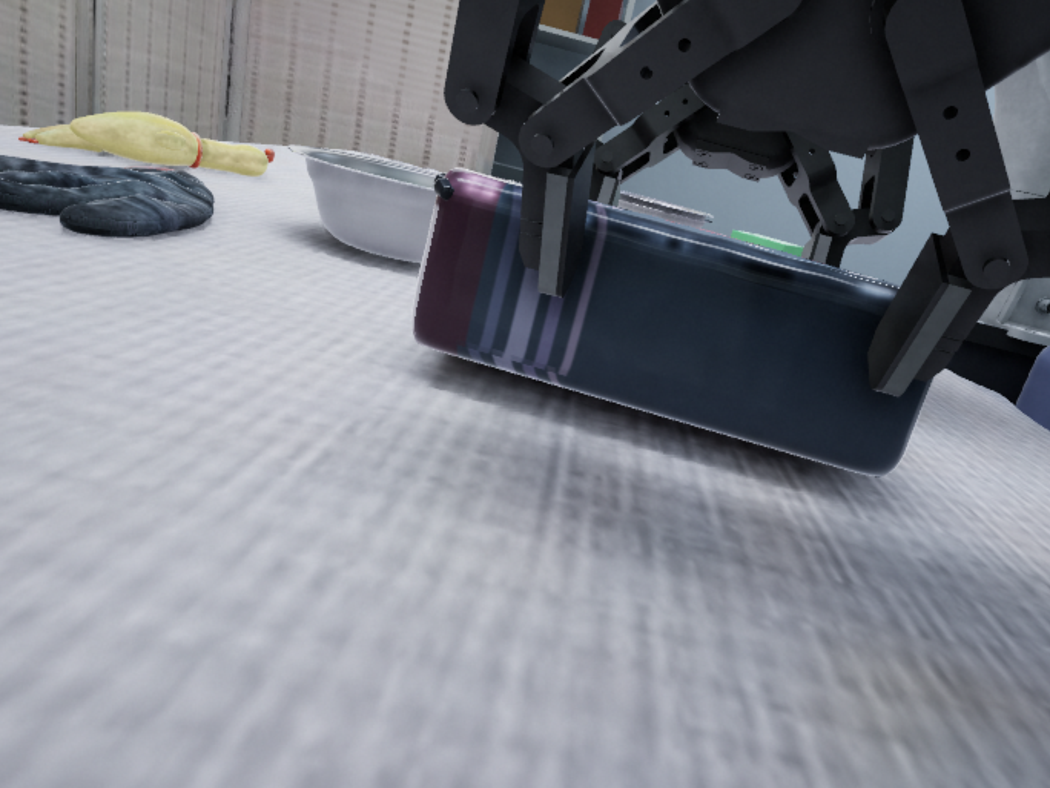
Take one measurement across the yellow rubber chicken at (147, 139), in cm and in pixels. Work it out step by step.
True span ≈ 3.5 cm
Opposite edges: (144, 162), (152, 113)
Span in pixels = √((152 − 144)² + (162 − 113)²) = 50 px
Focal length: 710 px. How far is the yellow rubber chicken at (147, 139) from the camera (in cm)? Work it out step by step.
Distance = focal length × true span ÷ span in pixels = 710 × 3.5 ÷ 50 = 49.7 cm
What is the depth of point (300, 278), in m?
0.30
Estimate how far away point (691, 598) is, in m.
0.14
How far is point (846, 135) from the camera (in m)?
0.14
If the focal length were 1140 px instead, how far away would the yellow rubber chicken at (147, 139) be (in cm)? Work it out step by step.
Distance = focal length × true span ÷ span in pixels = 1140 × 3.5 ÷ 50 = 79.8 cm
